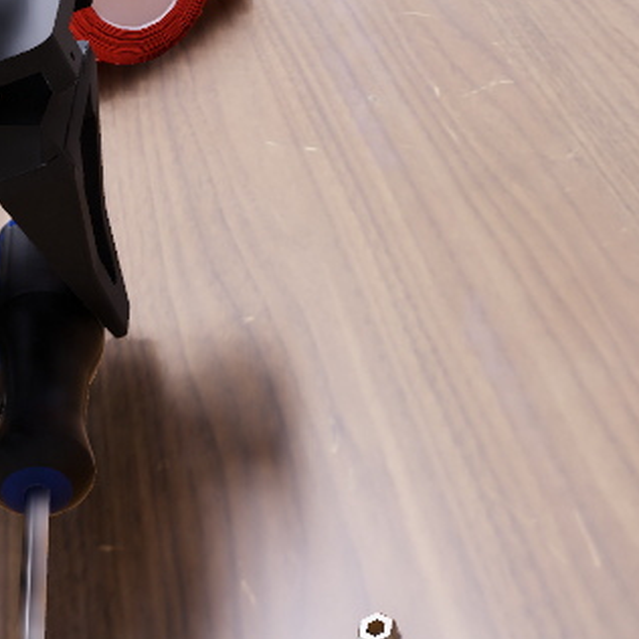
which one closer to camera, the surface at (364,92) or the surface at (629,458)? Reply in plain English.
Looking at the surface at (364,92) and the surface at (629,458), the camera sits closer to the surface at (629,458).
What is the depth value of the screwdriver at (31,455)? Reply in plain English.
The camera depth at the screwdriver at (31,455) is 32.8 centimetres.
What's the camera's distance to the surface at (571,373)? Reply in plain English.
The camera sees the surface at (571,373) at a depth of 37.3 centimetres.
